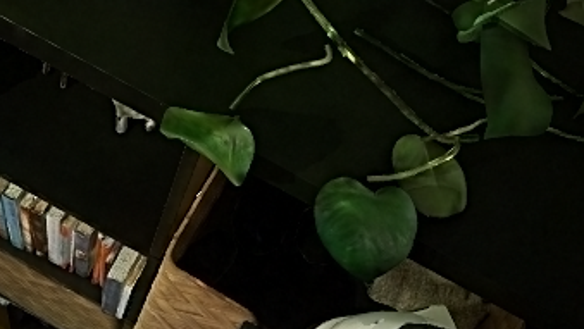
Can you tell how far the surface at x=138, y=23 is from the camera?
Answer:
Approx. 26.4 in
Can you tell how far the surface at x=359, y=242 is from the camera?
Answer:
Approx. 25.5 in
Can you tell how far the surface at x=28, y=85 is from the camera?
Answer:
Approx. 40.2 in
